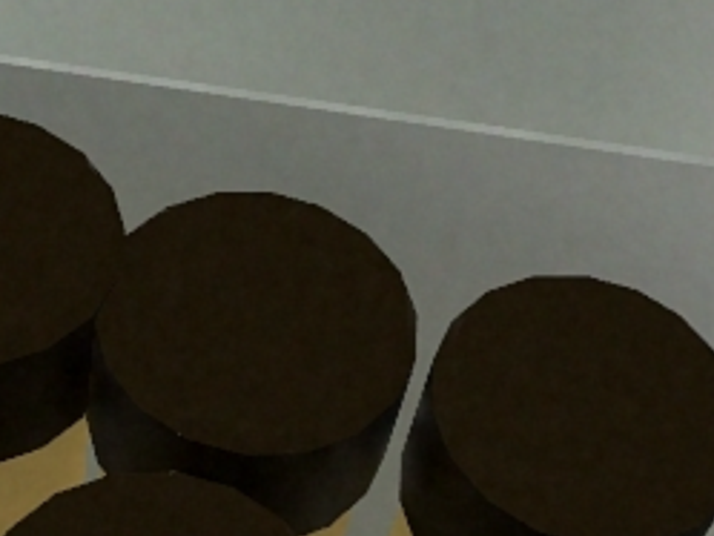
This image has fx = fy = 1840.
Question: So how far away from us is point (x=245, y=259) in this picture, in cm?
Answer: about 18.2 centimeters

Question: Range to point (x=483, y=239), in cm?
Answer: about 19.6 centimeters

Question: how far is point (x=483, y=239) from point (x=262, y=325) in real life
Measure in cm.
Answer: about 3.1 centimeters

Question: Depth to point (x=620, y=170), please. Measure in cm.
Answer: about 18.3 centimeters

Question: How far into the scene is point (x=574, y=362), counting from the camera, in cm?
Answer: about 18.1 centimeters

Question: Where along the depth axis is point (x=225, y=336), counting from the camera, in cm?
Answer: about 17.6 centimeters

